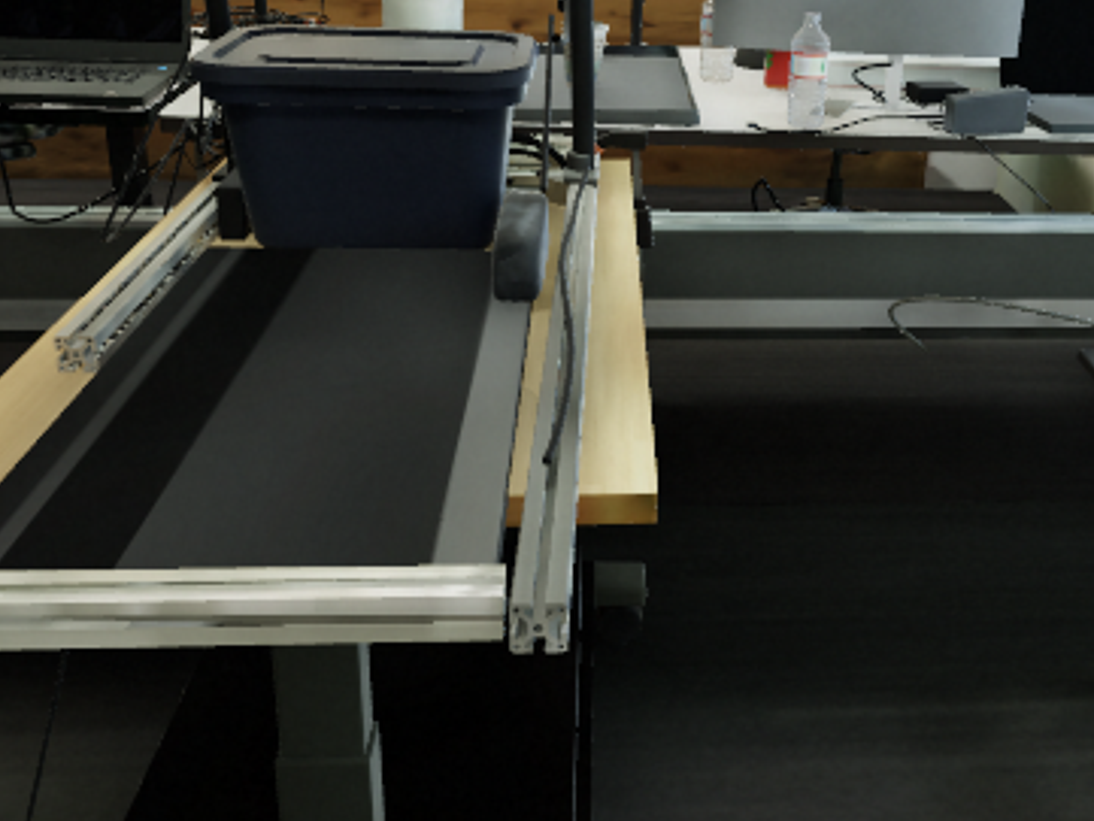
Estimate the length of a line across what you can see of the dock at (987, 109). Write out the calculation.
True span ≈ 15.2 cm
Edge pixels: (945, 112), (1027, 108)
Apparent span = √((1027 − 945)² + (112 − 108)²) = 82 px
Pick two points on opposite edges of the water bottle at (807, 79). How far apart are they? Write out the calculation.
True span ≈ 18.2 cm
Edge pixels: (804, 130), (811, 24)
Apparent span = √((811 − 804)² + (130 − 24)²) = 106 px
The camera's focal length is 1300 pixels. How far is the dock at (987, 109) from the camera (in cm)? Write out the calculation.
Depth = focal length × true span / apparent span = 1300 × 15.2 / 82 = 241.0 cm
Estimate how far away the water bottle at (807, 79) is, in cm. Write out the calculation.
Depth = focal length × true span / apparent span = 1300 × 18.2 / 106 = 223.2 cm
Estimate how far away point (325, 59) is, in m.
1.528
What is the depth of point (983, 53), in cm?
242.9
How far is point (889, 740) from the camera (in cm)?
191.2
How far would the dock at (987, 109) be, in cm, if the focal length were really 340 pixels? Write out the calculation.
Depth = focal length × true span / apparent span = 340 × 15.2 / 82 = 63.0 cm
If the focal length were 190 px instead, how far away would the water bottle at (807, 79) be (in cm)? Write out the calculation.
Depth = focal length × true span / apparent span = 190 × 18.2 / 106 = 32.6 cm
